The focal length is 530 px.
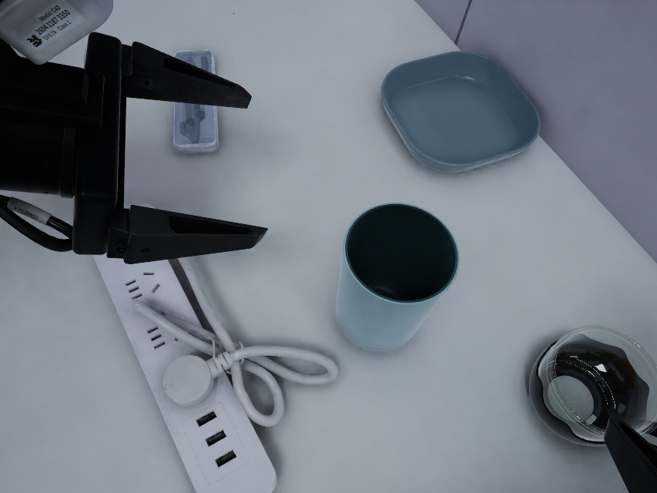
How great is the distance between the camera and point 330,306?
0.420m

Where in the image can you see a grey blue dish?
(458, 127)

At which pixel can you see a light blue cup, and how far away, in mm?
(375, 310), 328 mm

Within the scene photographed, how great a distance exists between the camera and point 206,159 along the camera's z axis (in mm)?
483

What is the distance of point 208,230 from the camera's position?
0.870 feet

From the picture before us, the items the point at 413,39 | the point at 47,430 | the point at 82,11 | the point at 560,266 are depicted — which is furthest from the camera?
the point at 413,39

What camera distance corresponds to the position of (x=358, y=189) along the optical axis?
1.571ft

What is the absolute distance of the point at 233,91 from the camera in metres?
0.315

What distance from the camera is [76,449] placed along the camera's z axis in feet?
1.158

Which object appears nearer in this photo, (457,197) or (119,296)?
(119,296)

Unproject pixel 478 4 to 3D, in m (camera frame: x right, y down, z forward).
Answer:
(0.149, -0.240, 0.533)

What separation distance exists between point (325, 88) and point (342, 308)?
264 millimetres

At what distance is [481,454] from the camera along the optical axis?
0.374m

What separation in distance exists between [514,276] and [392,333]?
147 mm

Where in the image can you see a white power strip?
[146, 290]

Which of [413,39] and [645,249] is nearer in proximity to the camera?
[645,249]

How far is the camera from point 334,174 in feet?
1.591

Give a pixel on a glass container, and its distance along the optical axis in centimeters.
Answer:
(577, 377), 40.1 centimeters

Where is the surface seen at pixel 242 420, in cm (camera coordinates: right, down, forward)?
(-5.6, 11.3, 34.3)

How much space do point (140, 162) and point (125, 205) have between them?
0.201 feet

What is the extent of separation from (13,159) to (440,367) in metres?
0.312
